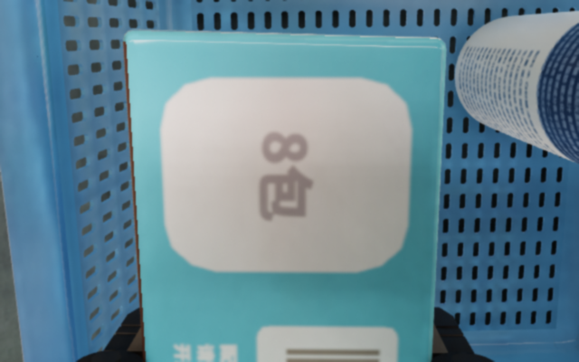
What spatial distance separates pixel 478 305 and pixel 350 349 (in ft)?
0.741

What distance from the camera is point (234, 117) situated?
10.5 cm

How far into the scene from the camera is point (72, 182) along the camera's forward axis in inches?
8.29

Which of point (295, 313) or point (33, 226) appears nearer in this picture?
point (295, 313)

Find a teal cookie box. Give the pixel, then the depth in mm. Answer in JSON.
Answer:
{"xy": [261, 230], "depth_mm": 109}

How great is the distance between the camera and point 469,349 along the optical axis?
0.422ft

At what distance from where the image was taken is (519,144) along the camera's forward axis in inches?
11.97

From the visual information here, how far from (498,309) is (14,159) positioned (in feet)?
0.766

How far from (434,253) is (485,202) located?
212mm

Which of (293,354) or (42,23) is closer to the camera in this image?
(293,354)

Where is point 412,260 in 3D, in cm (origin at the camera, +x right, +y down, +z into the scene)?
(2.1, 1.3, 10.9)

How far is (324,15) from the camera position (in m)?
0.289

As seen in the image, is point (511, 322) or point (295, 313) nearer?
point (295, 313)

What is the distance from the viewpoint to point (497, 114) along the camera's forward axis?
9.65 inches

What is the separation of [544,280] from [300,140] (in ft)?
0.827

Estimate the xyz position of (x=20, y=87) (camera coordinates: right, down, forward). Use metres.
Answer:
(-0.079, -0.028, 0.193)

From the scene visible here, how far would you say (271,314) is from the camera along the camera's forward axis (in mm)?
112

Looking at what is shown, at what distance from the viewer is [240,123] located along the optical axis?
10.5 centimetres
